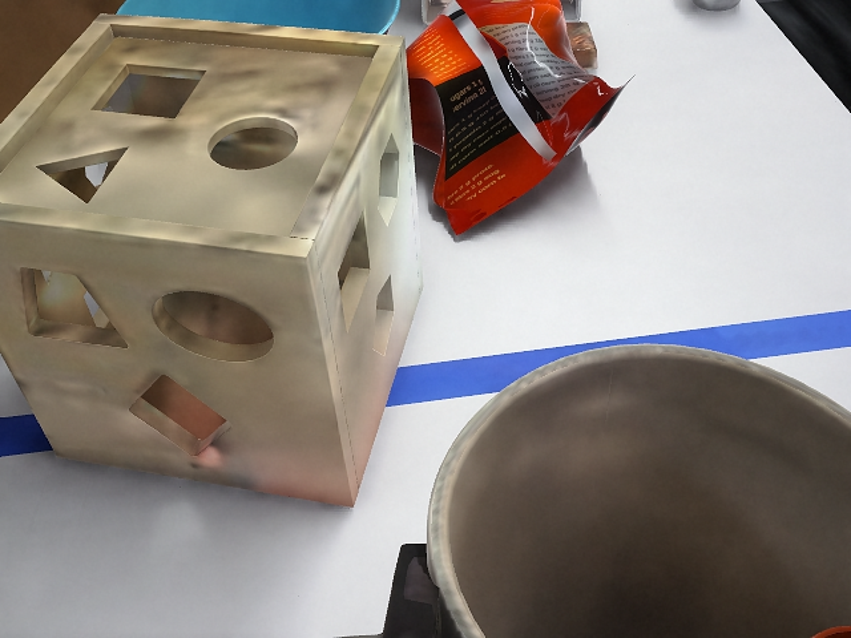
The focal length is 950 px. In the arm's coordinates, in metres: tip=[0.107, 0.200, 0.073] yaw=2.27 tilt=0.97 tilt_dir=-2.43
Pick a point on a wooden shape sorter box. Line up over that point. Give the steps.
Wooden shape sorter box: at (184, 380)
Spot straight below the gripper: below the picture
Offset right in the picture: about -0.146 m
Offset up in the picture: about 0.151 m
Picture right, in the arm's axes = (cos(yaw), sin(yaw)) = (cos(2.27), sin(2.27)) = (-0.644, 0.765)
Picture up, in the arm's axes = (-sin(yaw), cos(yaw)) = (-0.765, -0.644)
Move = offset right * picture right + offset up * picture up = -0.146 * (-0.644, 0.765) + 0.151 * (-0.765, -0.644) = (-0.021, -0.209) m
New position = tip + move = (0.107, 0.200) + (-0.021, -0.209) = (0.086, -0.009) m
Length of the move = sqrt((-0.021)^2 + (-0.209)^2) = 0.210 m
Lined up already (within 0.02 m)? 0.210 >= 0.02, so no
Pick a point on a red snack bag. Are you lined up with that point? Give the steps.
Red snack bag: at (501, 67)
Spot straight below the gripper: below the picture
Offset right in the picture: about -0.020 m
Offset up in the picture: about 0.384 m
Picture right, in the arm's axes = (cos(yaw), sin(yaw)) = (cos(2.27), sin(2.27)) = (-0.644, 0.765)
Picture up, in the arm's axes = (-sin(yaw), cos(yaw)) = (-0.765, -0.644)
Move = offset right * picture right + offset up * picture up = -0.020 * (-0.644, 0.765) + 0.384 * (-0.765, -0.644) = (-0.281, -0.263) m
New position = tip + move = (0.107, 0.200) + (-0.281, -0.263) = (-0.174, -0.063) m
Length of the move = sqrt((-0.281)^2 + (-0.263)^2) = 0.385 m
Lined up (within 0.02 m)? 0.385 >= 0.02, so no
